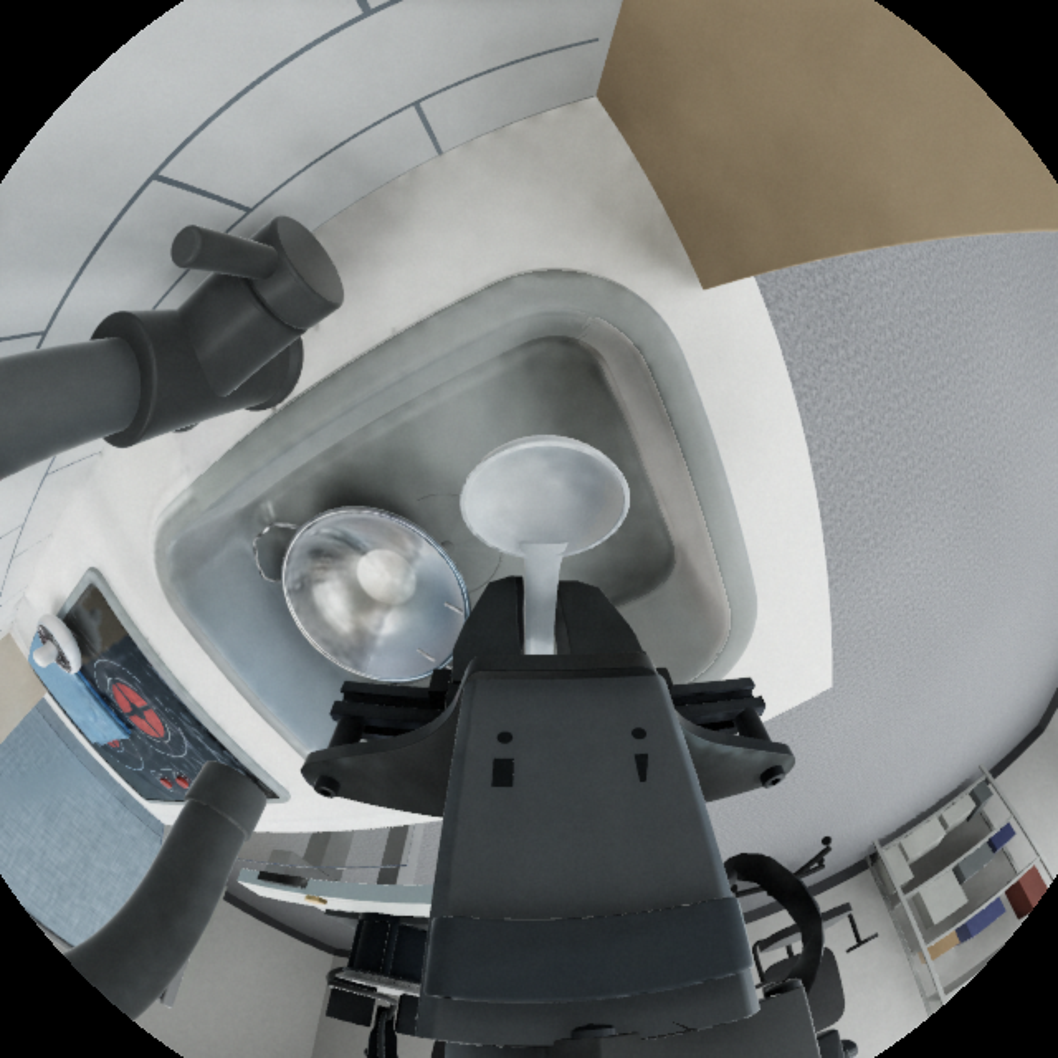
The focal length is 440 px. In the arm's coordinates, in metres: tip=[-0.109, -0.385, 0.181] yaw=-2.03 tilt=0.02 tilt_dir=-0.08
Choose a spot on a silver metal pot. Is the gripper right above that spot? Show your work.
Silver metal pot: at (371, 576)
Spot straight below the gripper: (537, 512)
Gap right in the picture ≈ -0.089 m
Gap up in the picture ≈ -0.036 m
Picture right, in the arm's axes = (cos(yaw), sin(yaw)) = (cos(-2.03), sin(-2.03)) = (-0.443, -0.896)
Picture up, in the arm's axes = (-sin(yaw), cos(yaw)) = (0.896, -0.443)
Move = gap right × picture right + gap up × picture up = -0.089 × (-0.443, -0.896) + (-0.036) × (0.896, -0.443) = (0.007, 0.096) m
Target = tip + move = (-0.109, -0.385) + (0.007, 0.096) = (-0.102, -0.289) m
Distance to move = √(0.007² + 0.096²) = 0.096 m
Lined up (within 0.02 m)? 0.096 ≥ 0.02, so no
